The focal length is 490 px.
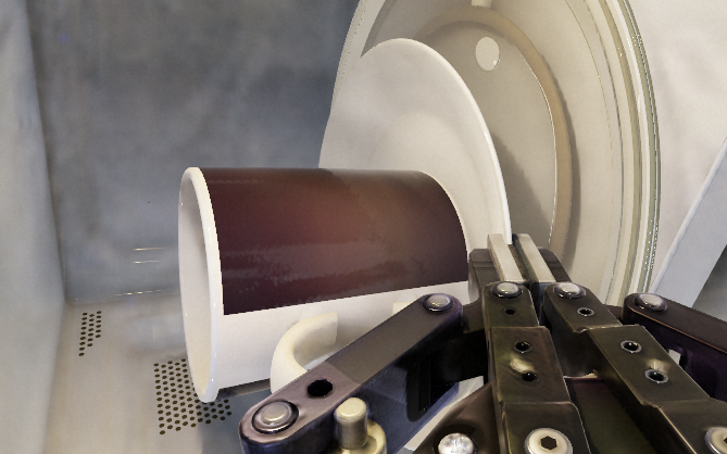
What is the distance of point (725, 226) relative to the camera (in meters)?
0.145

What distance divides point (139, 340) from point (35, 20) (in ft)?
0.650

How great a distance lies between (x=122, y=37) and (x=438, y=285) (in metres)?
0.244

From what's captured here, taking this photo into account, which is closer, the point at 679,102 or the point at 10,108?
the point at 679,102

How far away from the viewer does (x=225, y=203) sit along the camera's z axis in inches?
6.44

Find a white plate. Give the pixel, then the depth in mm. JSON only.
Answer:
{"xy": [391, 118], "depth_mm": 253}

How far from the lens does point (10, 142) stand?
216mm

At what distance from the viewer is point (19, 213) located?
22.6 centimetres

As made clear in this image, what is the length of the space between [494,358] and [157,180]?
313 millimetres

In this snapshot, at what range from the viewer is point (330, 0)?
13.06 inches

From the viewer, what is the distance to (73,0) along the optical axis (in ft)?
0.924

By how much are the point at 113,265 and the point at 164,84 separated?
0.130 m

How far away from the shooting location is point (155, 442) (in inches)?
11.14

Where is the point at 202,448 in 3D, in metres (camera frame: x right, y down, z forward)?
(-0.087, 0.122, 0.283)

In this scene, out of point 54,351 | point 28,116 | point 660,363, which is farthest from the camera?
point 54,351

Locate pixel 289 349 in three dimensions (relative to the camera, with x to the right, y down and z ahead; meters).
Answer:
(-0.021, 0.037, 0.151)

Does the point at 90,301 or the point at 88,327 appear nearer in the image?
the point at 88,327

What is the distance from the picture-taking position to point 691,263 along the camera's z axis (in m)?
0.148
